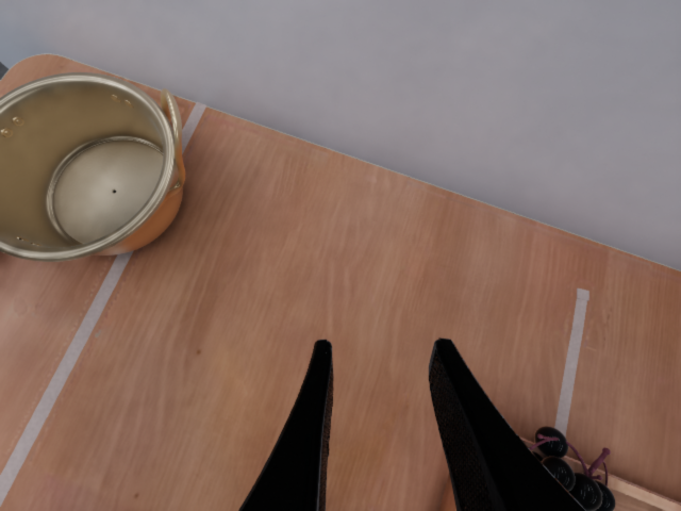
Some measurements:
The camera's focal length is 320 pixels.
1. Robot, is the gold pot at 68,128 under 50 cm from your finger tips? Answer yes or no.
yes
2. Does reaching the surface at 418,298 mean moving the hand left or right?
right
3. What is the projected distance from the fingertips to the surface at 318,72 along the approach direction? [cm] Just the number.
21.7
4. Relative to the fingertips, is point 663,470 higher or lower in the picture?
lower
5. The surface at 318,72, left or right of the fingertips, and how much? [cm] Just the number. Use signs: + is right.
-3.3
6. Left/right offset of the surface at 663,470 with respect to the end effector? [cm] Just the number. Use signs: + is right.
28.3
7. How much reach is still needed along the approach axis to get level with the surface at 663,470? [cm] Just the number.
3.4
